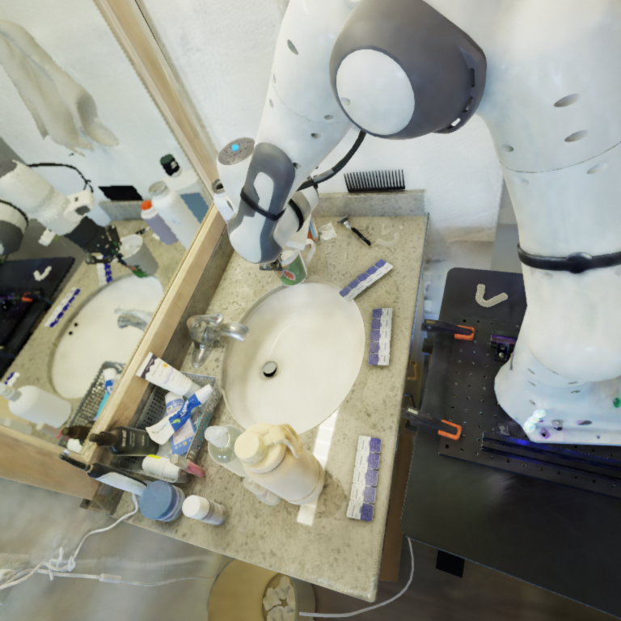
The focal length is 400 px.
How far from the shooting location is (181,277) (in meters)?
0.993

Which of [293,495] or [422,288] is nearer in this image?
[293,495]

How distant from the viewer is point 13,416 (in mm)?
650

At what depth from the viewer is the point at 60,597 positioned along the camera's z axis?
29.93 inches

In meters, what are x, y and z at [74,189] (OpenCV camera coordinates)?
(-0.426, -0.219, 0.723)

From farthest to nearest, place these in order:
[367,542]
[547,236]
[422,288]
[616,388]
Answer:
[422,288] → [367,542] → [616,388] → [547,236]

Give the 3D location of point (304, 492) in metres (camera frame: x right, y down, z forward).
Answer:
(-0.011, 0.318, 0.699)

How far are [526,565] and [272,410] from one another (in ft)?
2.014

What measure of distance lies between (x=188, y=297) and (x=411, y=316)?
55.5cm

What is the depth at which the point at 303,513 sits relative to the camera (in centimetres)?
74.7

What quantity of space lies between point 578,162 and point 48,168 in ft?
2.483

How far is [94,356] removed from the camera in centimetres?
78.6

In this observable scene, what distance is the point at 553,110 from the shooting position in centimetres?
29.4

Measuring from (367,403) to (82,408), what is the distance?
22.10 inches

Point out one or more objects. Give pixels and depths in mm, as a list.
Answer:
- toiletry basket [216, 397]: 905 mm
- beige bottle [310, 474]: 684 mm
- purple white packet strip [369, 496]: 729 mm

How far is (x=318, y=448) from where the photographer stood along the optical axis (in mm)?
807

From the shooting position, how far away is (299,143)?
18.42 inches

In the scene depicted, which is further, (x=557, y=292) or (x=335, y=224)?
(x=335, y=224)
